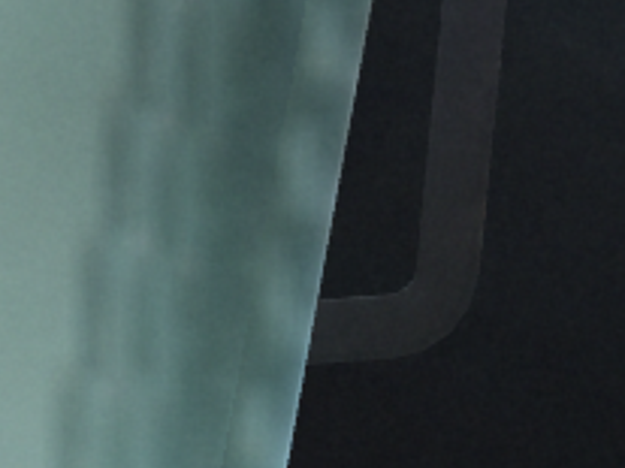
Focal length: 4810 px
Estimate how far point <113, 185> lies from point <215, 19> in the physical scene. In inches, please. Answer in JSON.
=> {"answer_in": 0.4}
Would point <64, 67> be more than 17 inches from the camera in this shot? Answer in JSON.
=> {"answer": false}
Point <140, 188> is less than 8.3 inches from camera, true? Answer in JSON.
=> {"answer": false}
Give the depth of point <143, 397> relative to the camera. In inches, please. Answer in JSON.
=> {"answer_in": 11.1}
Give me the range from the camera to point <40, 152>. In inches, please. Answer in JSON.
=> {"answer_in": 11.0}
Could you work out the distance between point <64, 67> and point <40, 152>, in inches? Answer in JSON.
=> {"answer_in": 0.2}
Along the viewing direction, how far away is point <215, 19>, in inches? Answer in JSON.
=> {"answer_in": 11.0}
